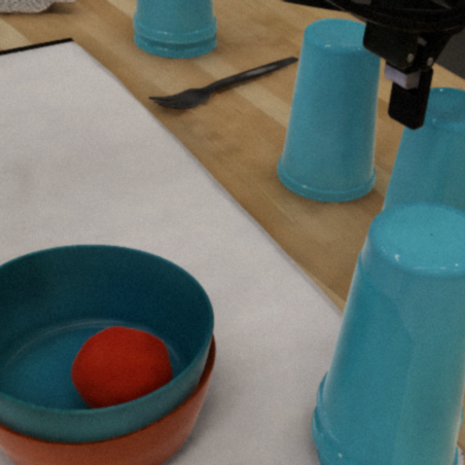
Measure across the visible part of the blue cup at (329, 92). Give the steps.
Physical span ~ 12.9 cm
Endpoints: (324, 201), (333, 18)
Span in pixels = sqrt((333 - 324)**2 + (201 - 18)**2) = 183 px
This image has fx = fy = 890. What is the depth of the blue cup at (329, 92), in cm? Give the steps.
Depth = focal length * physical span / span in pixels = 890 * 12.9 / 183 = 62.7 cm
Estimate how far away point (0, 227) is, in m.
0.58
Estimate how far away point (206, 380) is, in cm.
43.7
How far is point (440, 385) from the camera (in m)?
0.41
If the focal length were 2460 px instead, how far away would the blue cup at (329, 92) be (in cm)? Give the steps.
Depth = focal length * physical span / span in pixels = 2460 * 12.9 / 183 = 173.4 cm
